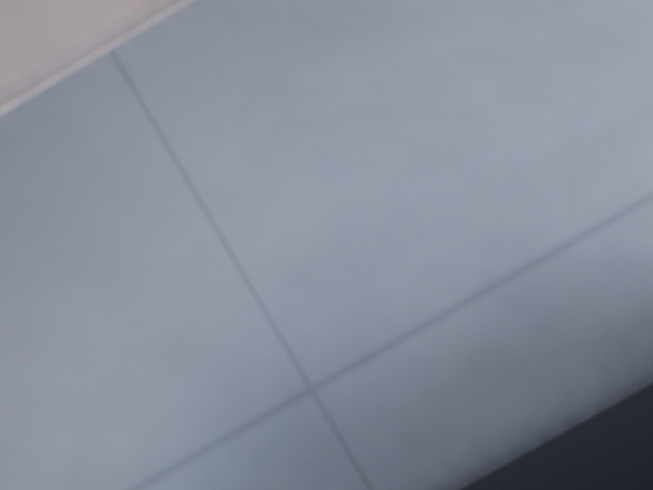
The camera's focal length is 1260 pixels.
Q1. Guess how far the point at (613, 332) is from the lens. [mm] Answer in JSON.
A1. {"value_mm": 1088}

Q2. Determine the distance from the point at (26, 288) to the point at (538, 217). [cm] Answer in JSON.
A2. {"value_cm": 43.2}

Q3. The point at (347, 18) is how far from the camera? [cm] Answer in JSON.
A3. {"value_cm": 102.9}

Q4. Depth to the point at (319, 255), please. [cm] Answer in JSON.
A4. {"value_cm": 105.9}

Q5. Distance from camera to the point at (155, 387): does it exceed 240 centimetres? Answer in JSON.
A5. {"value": false}

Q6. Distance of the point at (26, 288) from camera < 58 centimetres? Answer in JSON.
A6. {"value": false}

